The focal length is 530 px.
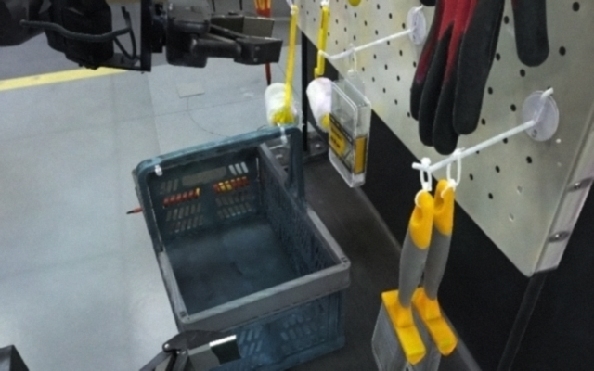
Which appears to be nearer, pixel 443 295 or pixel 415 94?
pixel 415 94

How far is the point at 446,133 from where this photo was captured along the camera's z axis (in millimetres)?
299

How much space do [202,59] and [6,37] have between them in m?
0.21

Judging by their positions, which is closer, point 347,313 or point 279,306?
point 279,306

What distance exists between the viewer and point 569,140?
1.166 ft

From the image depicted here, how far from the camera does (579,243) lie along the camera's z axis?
0.43m

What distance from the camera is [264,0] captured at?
78.8 centimetres

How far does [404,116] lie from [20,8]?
0.43 metres

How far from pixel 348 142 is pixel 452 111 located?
24.1cm

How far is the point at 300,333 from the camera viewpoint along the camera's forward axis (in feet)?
2.32

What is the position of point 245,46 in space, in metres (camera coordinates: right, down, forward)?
(-0.058, -0.155, 0.592)

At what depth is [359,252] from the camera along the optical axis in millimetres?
826

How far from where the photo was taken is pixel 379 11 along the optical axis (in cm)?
57.5

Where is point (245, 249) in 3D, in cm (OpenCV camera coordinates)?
(-8.1, 10.1, 83.2)

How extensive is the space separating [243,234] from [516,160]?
1.726ft

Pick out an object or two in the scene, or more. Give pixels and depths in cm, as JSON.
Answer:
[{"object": "paint roller", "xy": [284, 99], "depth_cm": 68.4}, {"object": "clear pack", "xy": [342, 151], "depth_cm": 55.0}, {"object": "blue grey basket", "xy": [233, 264], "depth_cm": 80.8}]

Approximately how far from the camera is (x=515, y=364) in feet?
1.88

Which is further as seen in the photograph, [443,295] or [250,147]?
[250,147]
